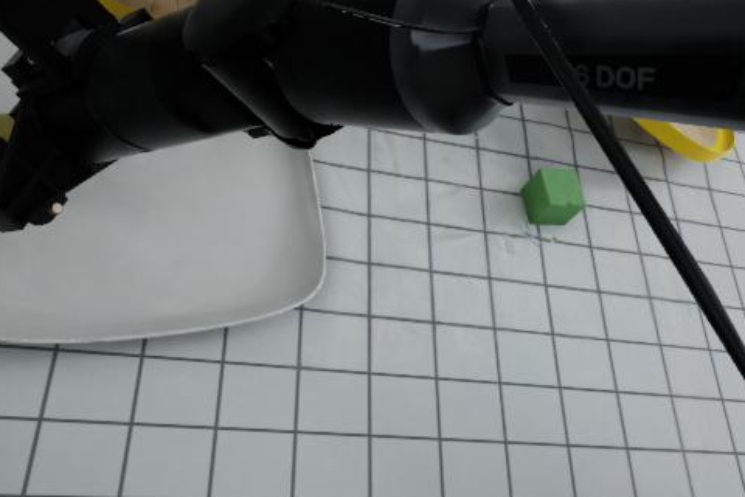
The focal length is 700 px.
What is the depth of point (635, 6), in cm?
16.3
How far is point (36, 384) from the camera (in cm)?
39.3
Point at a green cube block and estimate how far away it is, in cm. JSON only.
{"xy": [553, 193], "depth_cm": 54.2}
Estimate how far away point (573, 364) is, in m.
0.514
